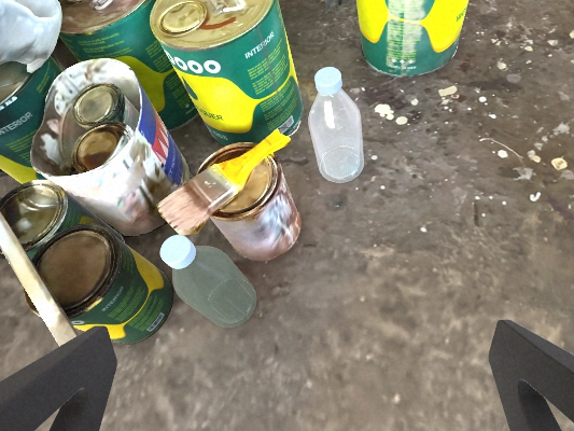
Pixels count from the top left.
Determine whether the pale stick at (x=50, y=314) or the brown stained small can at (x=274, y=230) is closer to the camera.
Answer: The pale stick
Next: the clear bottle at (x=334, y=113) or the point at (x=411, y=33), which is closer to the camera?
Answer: The clear bottle at (x=334, y=113)
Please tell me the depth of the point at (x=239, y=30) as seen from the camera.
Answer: 510mm
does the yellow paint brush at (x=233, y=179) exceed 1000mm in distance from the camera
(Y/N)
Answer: N
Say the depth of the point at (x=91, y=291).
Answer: 459mm
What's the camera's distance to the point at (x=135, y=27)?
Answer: 575mm
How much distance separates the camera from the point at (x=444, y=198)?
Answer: 569mm
